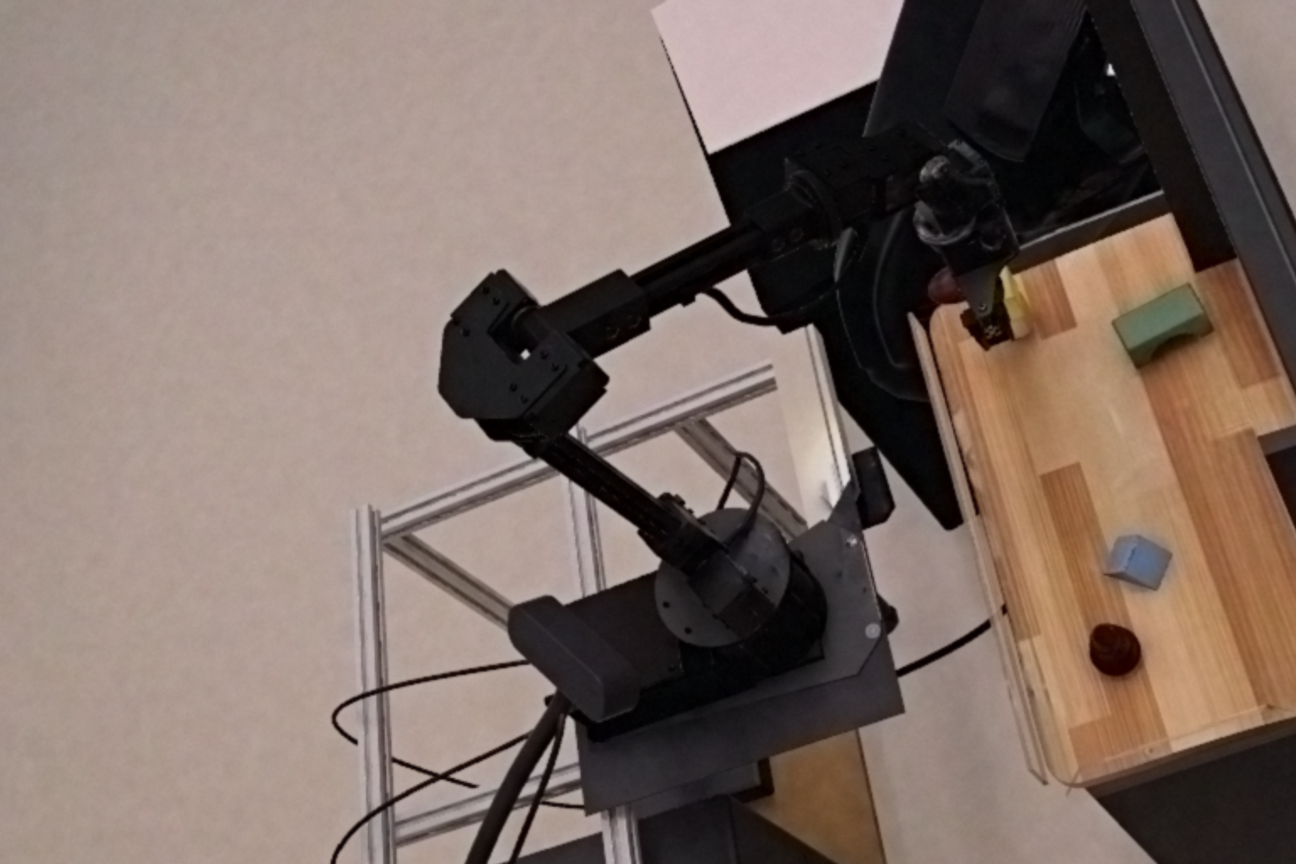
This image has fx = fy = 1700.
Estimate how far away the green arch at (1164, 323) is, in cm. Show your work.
Physical span: about 6.1 cm
Endpoints: (1122, 345), (1202, 305)
Span in the image = sqrt((1202 - 1122)^2 + (345 - 305)^2) = 89 px
Depth = focal length * physical span / span in the image = 1700 * 6.1 / 89 = 116.5 cm
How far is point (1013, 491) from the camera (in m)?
1.226
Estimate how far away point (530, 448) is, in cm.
97.7
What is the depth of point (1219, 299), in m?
1.223
